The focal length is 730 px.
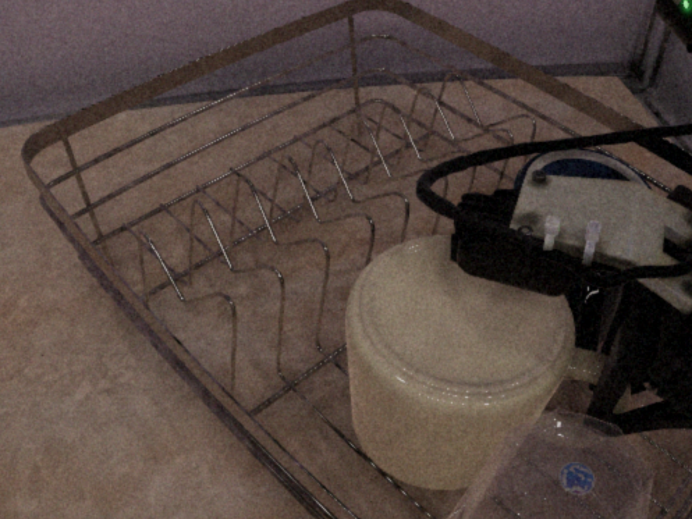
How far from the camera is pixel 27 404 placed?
0.406 m

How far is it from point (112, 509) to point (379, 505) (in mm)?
143

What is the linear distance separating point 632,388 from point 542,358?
67 mm

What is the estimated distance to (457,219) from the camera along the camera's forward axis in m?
0.267

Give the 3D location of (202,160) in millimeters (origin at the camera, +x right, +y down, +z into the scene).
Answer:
(-115, -78, 571)

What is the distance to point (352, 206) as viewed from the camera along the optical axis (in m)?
0.538

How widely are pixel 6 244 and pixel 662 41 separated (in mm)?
666

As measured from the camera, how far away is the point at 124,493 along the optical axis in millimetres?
370

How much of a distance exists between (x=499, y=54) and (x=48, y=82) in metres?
0.411

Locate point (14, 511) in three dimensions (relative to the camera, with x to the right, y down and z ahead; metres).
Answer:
(-0.183, 0.138, 0.357)

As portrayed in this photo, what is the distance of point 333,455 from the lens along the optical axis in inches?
15.47

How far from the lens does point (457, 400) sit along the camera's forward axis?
0.920 ft

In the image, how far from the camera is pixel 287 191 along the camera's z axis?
1.797ft

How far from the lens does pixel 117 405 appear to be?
1.343 feet

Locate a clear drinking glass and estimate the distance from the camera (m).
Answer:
(538, 516), 0.241 m
